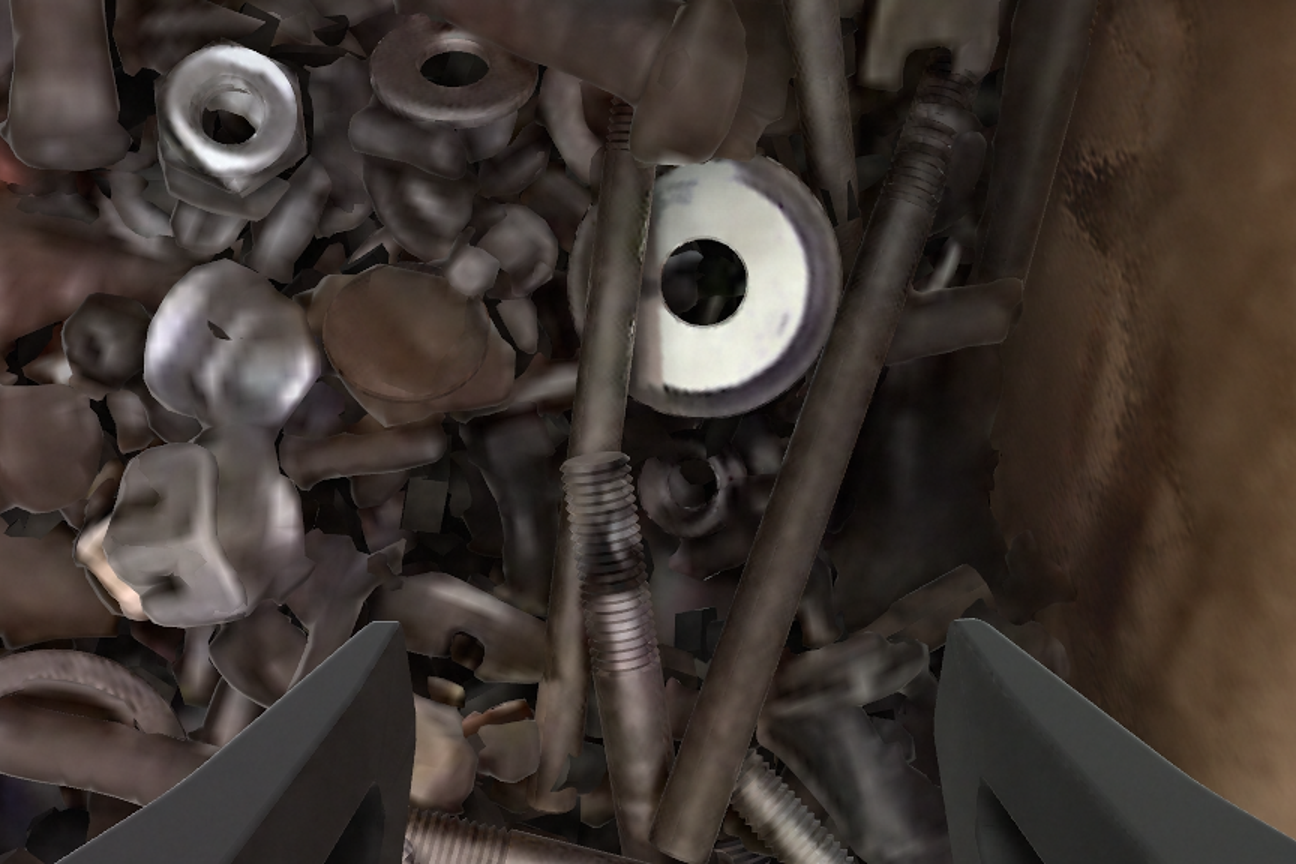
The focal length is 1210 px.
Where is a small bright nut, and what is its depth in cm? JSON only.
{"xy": [234, 176], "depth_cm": 15.0}
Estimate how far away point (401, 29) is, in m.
0.167
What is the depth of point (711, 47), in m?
0.149
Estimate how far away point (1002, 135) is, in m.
0.175
